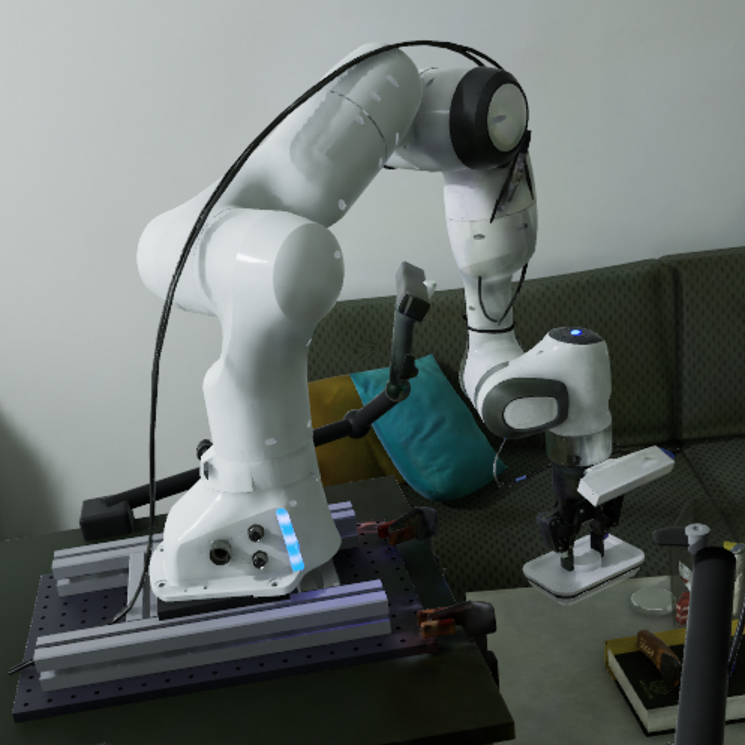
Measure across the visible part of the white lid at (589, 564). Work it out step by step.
Physical size ≈ 16.4 cm
Endpoints: (536, 589), (633, 545)
Size in the image = √((633 − 536)² + (589 − 545)²) = 107 px
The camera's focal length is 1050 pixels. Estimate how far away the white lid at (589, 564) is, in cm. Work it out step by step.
Depth = focal length × physical size ÷ size in the image = 1050 × 16.4 ÷ 107 = 160.9 cm
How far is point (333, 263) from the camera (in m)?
0.972
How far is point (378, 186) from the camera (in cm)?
228.9
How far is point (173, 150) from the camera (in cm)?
230.0
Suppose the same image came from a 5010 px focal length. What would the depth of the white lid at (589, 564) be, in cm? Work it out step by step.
Depth = focal length × physical size ÷ size in the image = 5010 × 16.4 ÷ 107 = 767.9 cm
